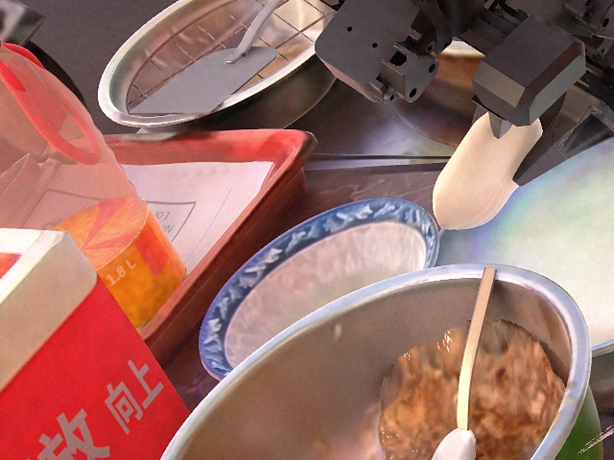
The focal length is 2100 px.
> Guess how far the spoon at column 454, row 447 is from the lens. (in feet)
3.9 ft
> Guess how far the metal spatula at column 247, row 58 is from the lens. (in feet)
5.6 ft
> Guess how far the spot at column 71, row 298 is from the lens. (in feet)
4.3 ft
